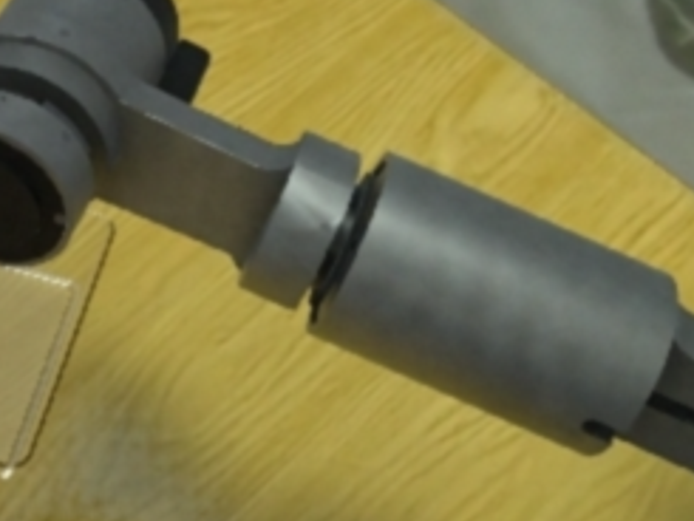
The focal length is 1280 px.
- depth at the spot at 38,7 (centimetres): 36.3
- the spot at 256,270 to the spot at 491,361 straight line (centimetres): 7.0
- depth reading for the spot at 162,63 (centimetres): 39.4
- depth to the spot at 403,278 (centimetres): 35.6
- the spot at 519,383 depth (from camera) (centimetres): 36.6
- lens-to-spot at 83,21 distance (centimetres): 36.2
